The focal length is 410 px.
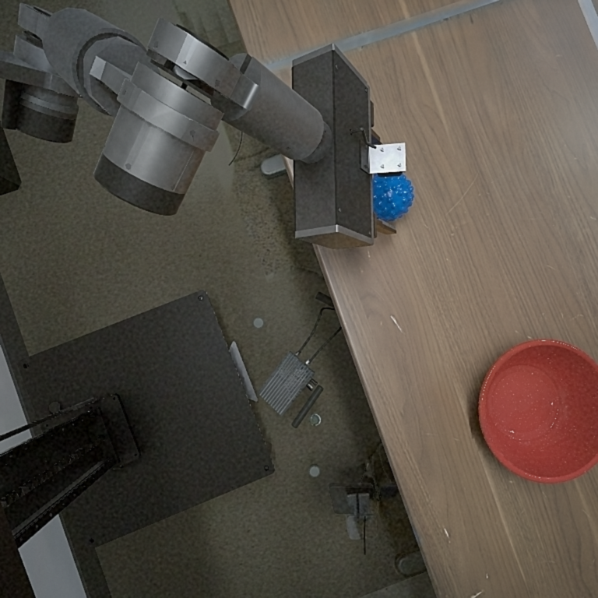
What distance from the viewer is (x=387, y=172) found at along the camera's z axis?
392 mm

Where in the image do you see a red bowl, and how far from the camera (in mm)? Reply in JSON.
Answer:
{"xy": [539, 433], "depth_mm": 533}

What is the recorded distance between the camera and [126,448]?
102.2cm

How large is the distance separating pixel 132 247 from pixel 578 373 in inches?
50.64

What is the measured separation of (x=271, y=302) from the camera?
140.0cm

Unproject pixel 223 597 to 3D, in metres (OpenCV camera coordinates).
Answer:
(-0.244, 0.970, 1.348)

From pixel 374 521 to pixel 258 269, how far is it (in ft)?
2.97

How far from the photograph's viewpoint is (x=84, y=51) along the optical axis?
0.29 metres

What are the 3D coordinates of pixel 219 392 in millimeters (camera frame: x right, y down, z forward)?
(-200, 238, 1052)

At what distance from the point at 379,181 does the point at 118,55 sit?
304 mm

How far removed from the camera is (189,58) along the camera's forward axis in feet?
0.72

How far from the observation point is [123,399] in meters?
1.04

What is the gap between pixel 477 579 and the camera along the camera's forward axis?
20.66 inches

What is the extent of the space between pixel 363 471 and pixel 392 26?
1.26 m

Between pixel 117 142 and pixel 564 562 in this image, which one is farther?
pixel 564 562

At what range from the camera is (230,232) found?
4.610ft

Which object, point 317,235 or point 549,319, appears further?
point 549,319

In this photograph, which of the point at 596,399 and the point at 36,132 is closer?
the point at 36,132
